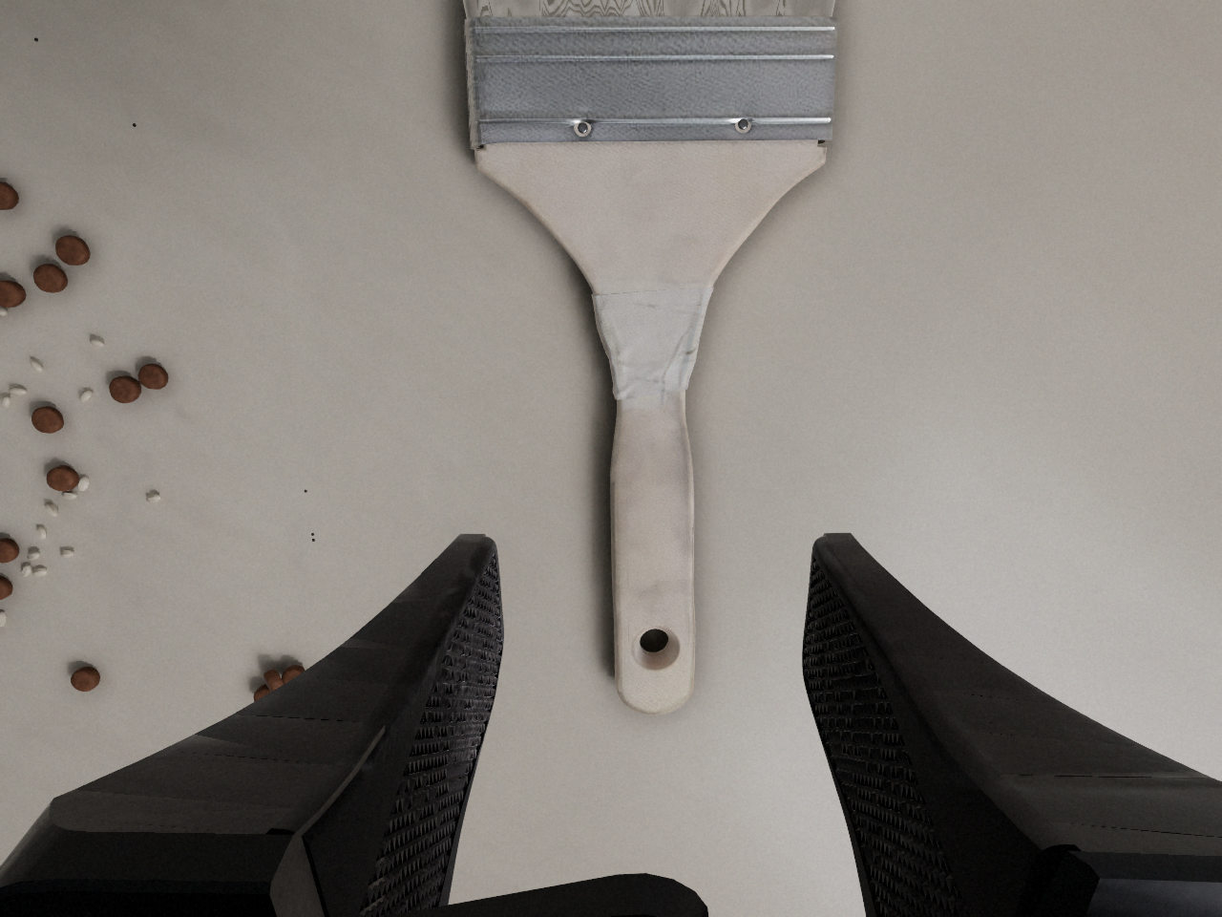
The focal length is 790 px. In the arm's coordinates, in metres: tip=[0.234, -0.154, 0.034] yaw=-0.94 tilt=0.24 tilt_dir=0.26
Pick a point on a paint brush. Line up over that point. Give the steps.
Paint brush: pixel (738, 91)
Going straight down, the gripper lands at: (616, 444)
Error right in the picture ≈ 0.031 m
Error up in the picture ≈ 0.090 m
Picture right, in the arm's axes = (cos(yaw), sin(yaw)) = (cos(-0.94), sin(-0.94)) = (0.590, -0.808)
Picture up, in the arm's axes = (-sin(yaw), cos(yaw)) = (0.808, 0.590)
Move = error right · picture right + error up · picture up = 0.031 · (0.590, -0.808) + 0.090 · (0.808, 0.590) = (0.091, 0.028) m
Target = tip + move = (0.234, -0.154) + (0.091, 0.028) = (0.325, -0.126) m
Distance to move = √(0.091² + 0.028²) = 0.095 m
Lined up to begin with (within 0.02 m)? 0.095 ≥ 0.02, so no
